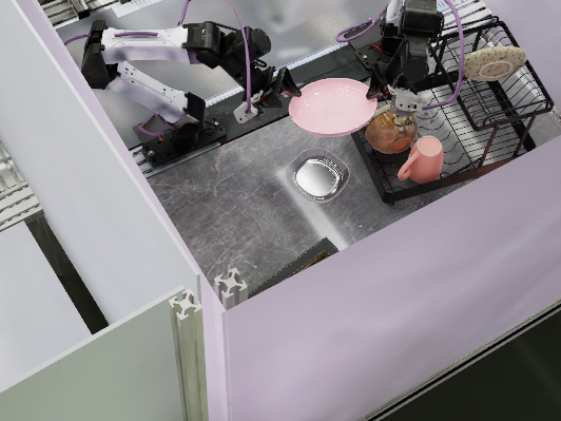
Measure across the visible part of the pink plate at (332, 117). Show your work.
Actual size ≈ 19.8 cm
Edges: (288, 107), (376, 107)
Size in pixels = 376 − 288 = 88 px
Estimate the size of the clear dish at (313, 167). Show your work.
Actual size ≈ 14.1 cm
Edges: (295, 157), (340, 192)
Size in pixels = √((340 − 295)² + (192 − 157)²) = 57 px
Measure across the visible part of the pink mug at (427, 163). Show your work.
Actual size ≈ 8.7 cm
Edges: (409, 154), (440, 171)
Size in pixels = √((440 − 409)² + (171 − 154)²) = 35 px
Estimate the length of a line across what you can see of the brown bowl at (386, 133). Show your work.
Actual size ≈ 12.1 cm
Edges: (366, 129), (416, 135)
Size in pixels = √((416 − 366)² + (135 − 129)²) = 50 px
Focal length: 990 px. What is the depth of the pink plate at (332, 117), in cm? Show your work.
Distance from the camera = focal length × actual size / size in pixels = 990 × 19.8 / 88 = 222.8 cm
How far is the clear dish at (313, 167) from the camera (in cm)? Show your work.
Distance from the camera = focal length × actual size / size in pixels = 990 × 14.1 / 57 = 244.9 cm
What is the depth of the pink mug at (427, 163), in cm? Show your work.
Distance from the camera = focal length × actual size / size in pixels = 990 × 8.7 / 35 = 246.1 cm
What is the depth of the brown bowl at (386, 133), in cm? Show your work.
Distance from the camera = focal length × actual size / size in pixels = 990 × 12.1 / 50 = 239.6 cm
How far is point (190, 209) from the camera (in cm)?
230.0
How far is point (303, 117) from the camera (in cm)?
223.7
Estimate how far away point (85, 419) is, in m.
1.309
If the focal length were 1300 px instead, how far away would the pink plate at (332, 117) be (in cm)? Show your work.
Distance from the camera = focal length × actual size / size in pixels = 1300 × 19.8 / 88 = 292.5 cm
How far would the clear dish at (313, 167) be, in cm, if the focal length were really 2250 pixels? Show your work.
Distance from the camera = focal length × actual size / size in pixels = 2250 × 14.1 / 57 = 556.6 cm
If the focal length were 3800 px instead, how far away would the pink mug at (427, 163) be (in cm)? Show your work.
Distance from the camera = focal length × actual size / size in pixels = 3800 × 8.7 / 35 = 944.6 cm
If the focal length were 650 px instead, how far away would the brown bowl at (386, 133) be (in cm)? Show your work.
Distance from the camera = focal length × actual size / size in pixels = 650 × 12.1 / 50 = 157.3 cm
